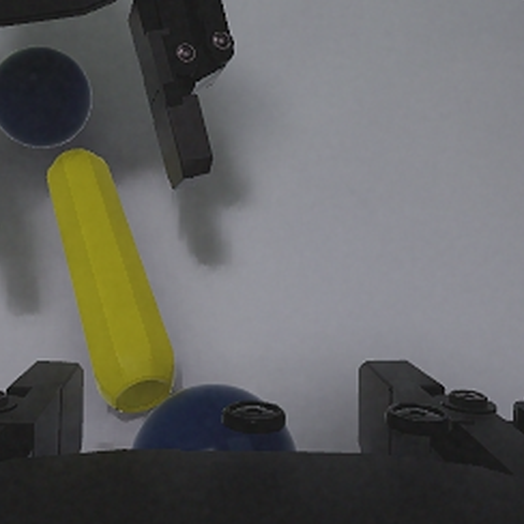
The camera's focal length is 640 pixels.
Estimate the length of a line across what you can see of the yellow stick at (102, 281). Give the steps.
True size ≈ 1.9 cm
Endpoints: (73, 289), (146, 270)
Size in pixels = sqrt((146 - 73)^2 + (289 - 270)^2) = 75 px
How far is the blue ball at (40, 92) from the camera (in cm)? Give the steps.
True size ≈ 3.3 cm
Endpoints: (40, 45), (40, 147)
Size in pixels = 147 - 45 = 102 px
Distance from the camera = focal length * true size / size in pixels = 640 * 3.3 / 102 = 20.7 cm
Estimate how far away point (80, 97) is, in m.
0.209
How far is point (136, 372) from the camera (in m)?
0.141
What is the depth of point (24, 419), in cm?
8.3
